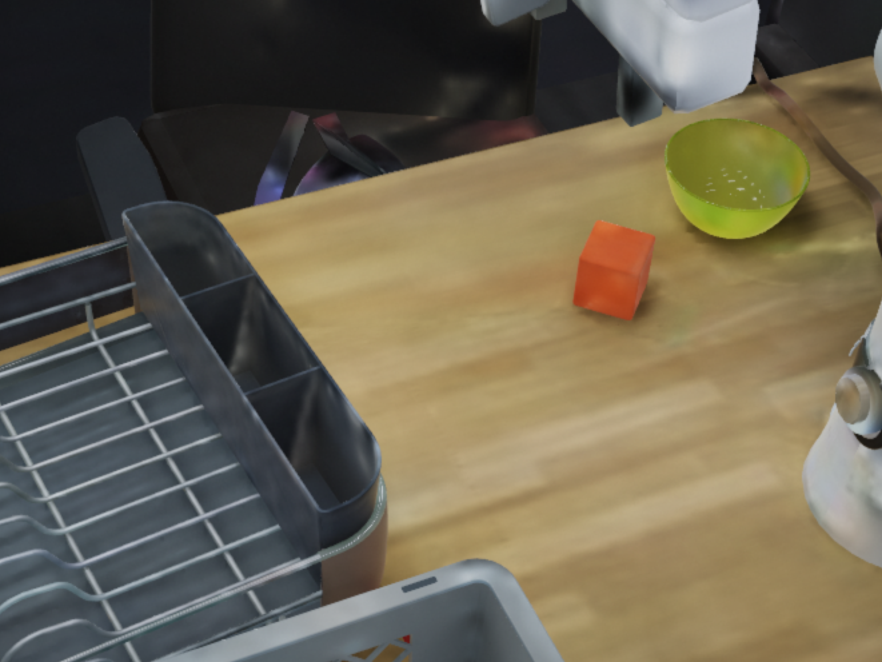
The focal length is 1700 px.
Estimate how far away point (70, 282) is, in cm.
120.4
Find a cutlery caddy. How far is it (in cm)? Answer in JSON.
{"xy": [216, 295], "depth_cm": 113.0}
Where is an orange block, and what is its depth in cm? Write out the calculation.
Pixel: (621, 267)
Edges: (601, 312), (625, 227)
Apparent span = sqrt((625 - 601)^2 + (312 - 227)^2) = 88 px
Actual span ≈ 7.0 cm
Distance from the camera = focal length * actual span / apparent span = 1700 * 7.0 / 88 = 135.2 cm
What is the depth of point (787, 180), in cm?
143.7
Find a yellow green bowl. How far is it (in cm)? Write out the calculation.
Pixel: (749, 167)
Edges: (667, 178), (809, 178)
Apparent span = 809 - 667 = 142 px
Actual span ≈ 12.1 cm
Distance from the camera = focal length * actual span / apparent span = 1700 * 12.1 / 142 = 144.9 cm
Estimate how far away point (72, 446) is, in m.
1.176
